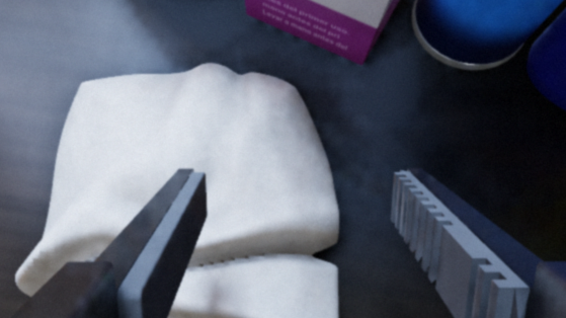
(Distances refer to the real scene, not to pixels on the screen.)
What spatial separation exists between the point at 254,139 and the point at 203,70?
32 mm

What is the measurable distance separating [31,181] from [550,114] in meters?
0.192

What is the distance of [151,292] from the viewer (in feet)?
0.198

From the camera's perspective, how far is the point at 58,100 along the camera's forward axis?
0.171 m

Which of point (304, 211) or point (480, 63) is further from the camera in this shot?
point (480, 63)

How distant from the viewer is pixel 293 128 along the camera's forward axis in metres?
0.155

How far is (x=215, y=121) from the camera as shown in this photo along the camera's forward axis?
14.7 centimetres

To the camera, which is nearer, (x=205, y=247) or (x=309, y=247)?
(x=205, y=247)

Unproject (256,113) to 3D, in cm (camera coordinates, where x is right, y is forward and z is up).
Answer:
(-0.9, 14.9, 1.5)

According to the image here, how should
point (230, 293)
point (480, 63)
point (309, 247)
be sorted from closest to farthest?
point (230, 293) → point (309, 247) → point (480, 63)

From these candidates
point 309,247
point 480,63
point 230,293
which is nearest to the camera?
point 230,293

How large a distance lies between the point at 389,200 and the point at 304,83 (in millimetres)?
54

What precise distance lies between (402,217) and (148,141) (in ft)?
0.273

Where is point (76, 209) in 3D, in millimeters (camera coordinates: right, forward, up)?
(-60, 131, -15)

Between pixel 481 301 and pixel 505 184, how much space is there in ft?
0.374

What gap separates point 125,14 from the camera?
0.183 metres

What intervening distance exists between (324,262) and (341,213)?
0.062ft

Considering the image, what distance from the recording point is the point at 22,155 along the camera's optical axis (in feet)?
0.538

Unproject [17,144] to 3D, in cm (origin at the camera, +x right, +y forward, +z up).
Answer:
(-9.8, 16.5, 0.5)

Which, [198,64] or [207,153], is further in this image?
[198,64]

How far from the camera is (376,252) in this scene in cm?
15.4

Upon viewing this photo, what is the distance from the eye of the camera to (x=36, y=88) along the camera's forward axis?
0.172m

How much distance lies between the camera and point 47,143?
0.543ft
